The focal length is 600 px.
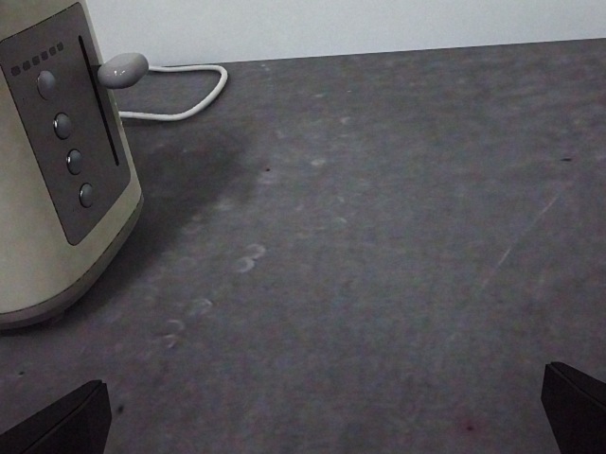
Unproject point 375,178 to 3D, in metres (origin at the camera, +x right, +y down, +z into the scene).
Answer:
(0.053, -0.036, 0.439)

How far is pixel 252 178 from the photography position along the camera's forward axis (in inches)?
18.09

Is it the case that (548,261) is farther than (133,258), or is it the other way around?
(133,258)

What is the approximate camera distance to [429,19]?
0.666 metres

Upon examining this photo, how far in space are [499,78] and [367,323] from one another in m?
0.369

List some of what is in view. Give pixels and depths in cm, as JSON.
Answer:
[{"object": "white power cord", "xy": [204, 103], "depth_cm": 59.1}]

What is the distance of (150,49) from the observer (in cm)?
72.8

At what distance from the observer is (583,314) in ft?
0.979

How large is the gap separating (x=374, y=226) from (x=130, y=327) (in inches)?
6.37

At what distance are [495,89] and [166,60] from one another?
39.6 cm

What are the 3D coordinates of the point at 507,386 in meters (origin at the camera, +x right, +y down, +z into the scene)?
(0.091, 0.071, 0.266)

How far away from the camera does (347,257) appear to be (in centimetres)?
36.0

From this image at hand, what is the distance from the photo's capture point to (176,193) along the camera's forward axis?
0.452 meters

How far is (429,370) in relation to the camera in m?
0.279

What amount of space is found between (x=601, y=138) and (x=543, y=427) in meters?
0.286

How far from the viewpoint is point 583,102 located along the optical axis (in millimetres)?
512

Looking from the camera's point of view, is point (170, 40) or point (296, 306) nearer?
point (296, 306)

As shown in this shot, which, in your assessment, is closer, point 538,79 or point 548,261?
point 548,261
